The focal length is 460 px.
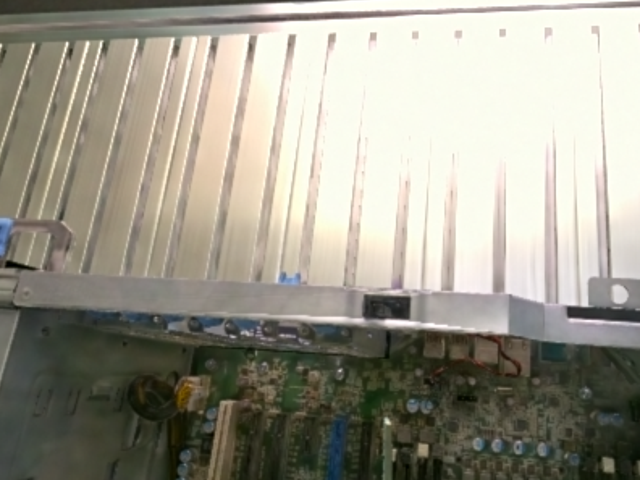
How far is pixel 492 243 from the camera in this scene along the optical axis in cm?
35.0

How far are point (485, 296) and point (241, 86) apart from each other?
0.367m

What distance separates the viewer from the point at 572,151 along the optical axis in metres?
0.354

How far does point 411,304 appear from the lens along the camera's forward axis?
0.183 metres

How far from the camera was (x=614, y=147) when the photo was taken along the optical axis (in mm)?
344

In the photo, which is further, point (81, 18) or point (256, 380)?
point (81, 18)

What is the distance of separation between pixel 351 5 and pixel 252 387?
364mm

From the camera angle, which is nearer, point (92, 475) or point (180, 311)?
point (180, 311)

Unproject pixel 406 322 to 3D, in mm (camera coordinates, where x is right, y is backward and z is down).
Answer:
(36, -181, 34)

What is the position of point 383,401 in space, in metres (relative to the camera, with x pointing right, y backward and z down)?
(0.047, -0.315, 0.115)

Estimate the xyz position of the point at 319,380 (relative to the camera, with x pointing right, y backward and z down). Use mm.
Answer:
(3, -333, 103)

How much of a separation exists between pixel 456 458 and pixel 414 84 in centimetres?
32.2

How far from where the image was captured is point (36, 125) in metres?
0.519

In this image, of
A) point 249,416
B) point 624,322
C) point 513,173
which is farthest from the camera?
point 513,173

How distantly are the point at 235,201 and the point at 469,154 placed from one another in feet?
0.687

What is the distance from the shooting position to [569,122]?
1.188 feet

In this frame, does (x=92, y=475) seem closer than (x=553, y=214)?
Yes

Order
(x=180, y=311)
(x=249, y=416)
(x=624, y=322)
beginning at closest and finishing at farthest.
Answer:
(x=624, y=322), (x=180, y=311), (x=249, y=416)

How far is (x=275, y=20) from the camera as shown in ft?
1.621

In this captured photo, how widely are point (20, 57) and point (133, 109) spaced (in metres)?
0.158

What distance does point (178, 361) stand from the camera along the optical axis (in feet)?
1.162

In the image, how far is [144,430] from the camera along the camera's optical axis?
0.305 meters

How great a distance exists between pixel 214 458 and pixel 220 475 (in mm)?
12
